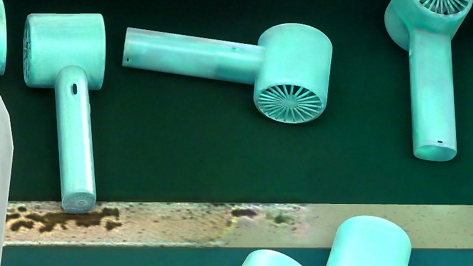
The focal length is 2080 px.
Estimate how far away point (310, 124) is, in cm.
151.5
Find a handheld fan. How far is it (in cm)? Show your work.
Position in the image: (65, 37)
Edge pixels: (64, 13), (64, 210)
Span in pixels = 210 − 13 = 197 px
Physical span ≈ 14.4 cm
Depth = focal length × physical span / span in pixels = 2080 × 14.4 / 197 = 152.0 cm
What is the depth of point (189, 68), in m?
1.50
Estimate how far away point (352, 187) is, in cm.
148.8
